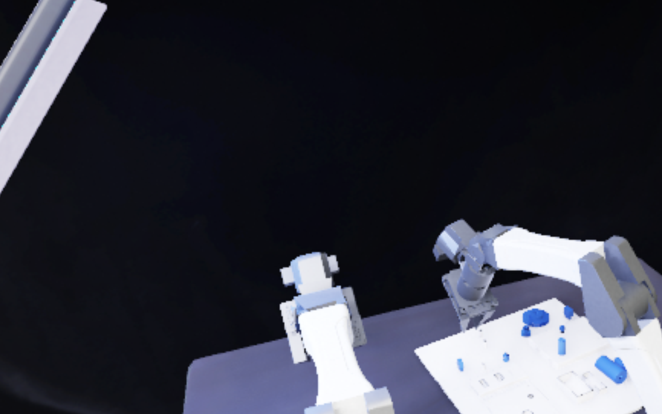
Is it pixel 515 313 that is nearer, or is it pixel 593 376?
pixel 593 376

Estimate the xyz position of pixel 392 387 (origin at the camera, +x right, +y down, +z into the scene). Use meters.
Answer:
(0.131, 0.387, 1.291)

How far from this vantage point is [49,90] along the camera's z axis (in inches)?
29.24

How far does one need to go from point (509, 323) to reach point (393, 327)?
280 mm

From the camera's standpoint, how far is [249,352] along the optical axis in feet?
4.919

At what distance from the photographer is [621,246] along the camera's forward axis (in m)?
0.867

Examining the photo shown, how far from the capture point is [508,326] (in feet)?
4.572

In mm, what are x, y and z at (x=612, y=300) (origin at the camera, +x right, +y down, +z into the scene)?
(397, 132, 828)

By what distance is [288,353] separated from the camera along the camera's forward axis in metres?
1.465

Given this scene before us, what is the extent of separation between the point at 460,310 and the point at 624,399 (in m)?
0.360

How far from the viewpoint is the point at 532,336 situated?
1.322 meters

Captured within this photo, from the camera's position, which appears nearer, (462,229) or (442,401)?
(462,229)

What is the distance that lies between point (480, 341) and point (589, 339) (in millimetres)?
236

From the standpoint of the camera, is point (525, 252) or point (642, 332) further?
point (525, 252)

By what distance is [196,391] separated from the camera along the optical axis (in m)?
1.400

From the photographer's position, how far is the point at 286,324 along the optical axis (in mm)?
1016

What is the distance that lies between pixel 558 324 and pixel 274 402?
665mm
